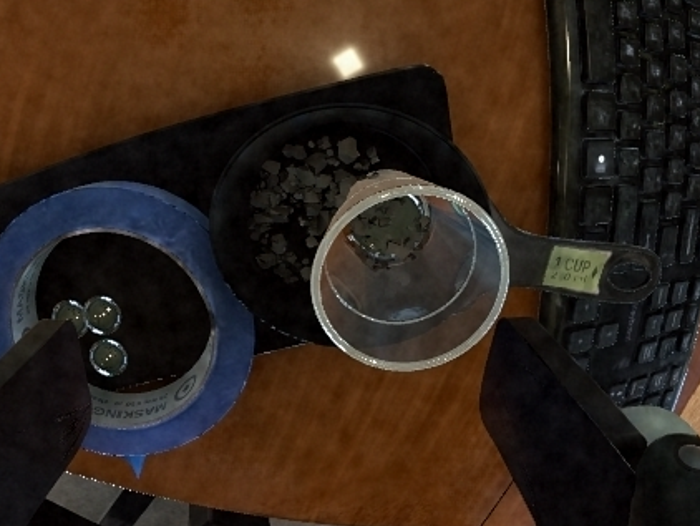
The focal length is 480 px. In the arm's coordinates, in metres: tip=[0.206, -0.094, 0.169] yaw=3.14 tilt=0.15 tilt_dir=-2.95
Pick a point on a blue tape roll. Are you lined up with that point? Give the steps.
Blue tape roll: pixel (161, 223)
Where the gripper would land: (257, 231)
Error right in the picture ≈ -0.032 m
Error up in the picture ≈ 0.007 m
Picture right, in the arm's axes = (cos(yaw), sin(yaw)) = (cos(3.14), sin(3.14)) = (-1.000, 0.002)
Picture up, in the arm's axes = (-sin(yaw), cos(yaw)) = (-0.002, -1.000)
Move = error right × picture right + error up × picture up = -0.032 × (-1.000, 0.002) + 0.007 × (-0.002, -1.000) = (0.032, -0.007) m
Target = tip + move = (0.206, -0.094) + (0.032, -0.007) = (0.238, -0.101) m
Distance to move = √(0.032² + (-0.007)²) = 0.033 m
Lined up (within 0.02 m)? 0.033 ≥ 0.02, so no
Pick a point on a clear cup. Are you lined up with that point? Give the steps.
Clear cup: pixel (410, 299)
Where the gripper would land: (257, 231)
Error right in the picture ≈ 0.046 m
Error up in the picture ≈ -0.015 m
Picture right, in the arm's axes = (cos(yaw), sin(yaw)) = (cos(3.14), sin(3.14)) = (-1.000, 0.002)
Picture up, in the arm's axes = (-sin(yaw), cos(yaw)) = (-0.002, -1.000)
Move = error right × picture right + error up × picture up = 0.046 × (-1.000, 0.002) + (-0.015) × (-0.002, -1.000) = (-0.046, 0.015) m
Target = tip + move = (0.206, -0.094) + (-0.046, 0.015) = (0.160, -0.079) m
Distance to move = √((-0.046)² + 0.015²) = 0.048 m
Lined up (within 0.02 m)? 0.048 ≥ 0.02, so no
